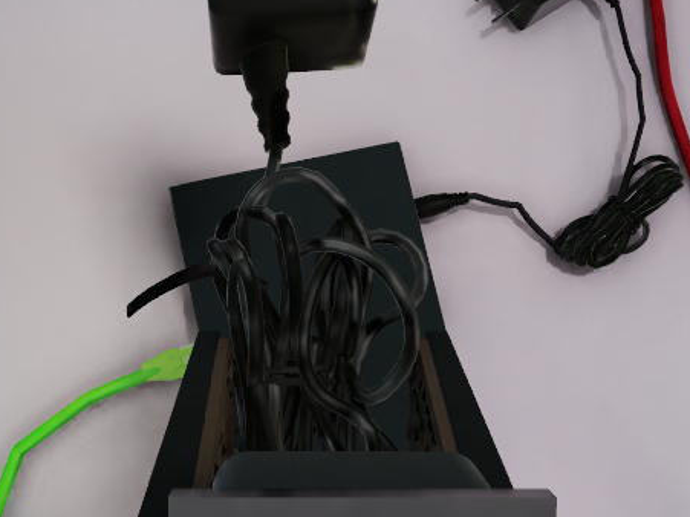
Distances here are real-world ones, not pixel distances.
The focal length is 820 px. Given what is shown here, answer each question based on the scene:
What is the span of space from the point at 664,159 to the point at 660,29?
0.065 meters

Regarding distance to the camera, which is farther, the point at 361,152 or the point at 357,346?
the point at 361,152

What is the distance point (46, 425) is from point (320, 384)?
8.11 inches

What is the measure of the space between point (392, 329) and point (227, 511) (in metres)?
0.286

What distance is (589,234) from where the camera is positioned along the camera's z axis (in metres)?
0.366

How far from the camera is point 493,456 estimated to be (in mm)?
126

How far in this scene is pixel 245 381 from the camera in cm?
15.5

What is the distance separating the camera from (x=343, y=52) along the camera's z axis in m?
0.174

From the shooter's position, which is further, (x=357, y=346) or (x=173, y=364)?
(x=173, y=364)

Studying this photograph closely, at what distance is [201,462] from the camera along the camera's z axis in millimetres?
123

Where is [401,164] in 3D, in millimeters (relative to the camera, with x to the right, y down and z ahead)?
(24, -40, 352)

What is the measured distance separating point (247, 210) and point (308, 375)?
36mm

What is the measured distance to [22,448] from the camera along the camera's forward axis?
31.8cm

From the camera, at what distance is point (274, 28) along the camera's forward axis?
16.4cm

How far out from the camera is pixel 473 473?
6.9 centimetres

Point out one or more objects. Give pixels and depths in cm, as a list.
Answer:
- green plug (176, 357): 32.9 cm
- green network cable (72, 412): 32.3 cm

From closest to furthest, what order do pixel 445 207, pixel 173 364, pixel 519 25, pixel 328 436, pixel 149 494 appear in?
pixel 149 494 < pixel 328 436 < pixel 173 364 < pixel 445 207 < pixel 519 25

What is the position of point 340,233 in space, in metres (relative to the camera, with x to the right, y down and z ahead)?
(-0.001, -0.005, 0.173)
